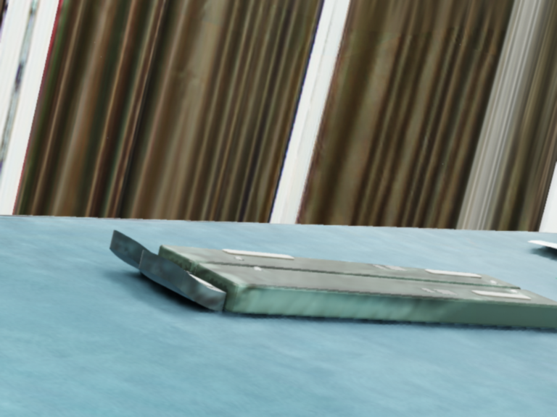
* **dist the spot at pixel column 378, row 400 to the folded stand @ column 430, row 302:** 159 millimeters
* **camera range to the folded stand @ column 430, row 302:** 639 millimeters
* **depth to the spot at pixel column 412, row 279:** 678 millimeters
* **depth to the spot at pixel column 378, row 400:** 487 millimeters
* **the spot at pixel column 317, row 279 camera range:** 612 millimeters
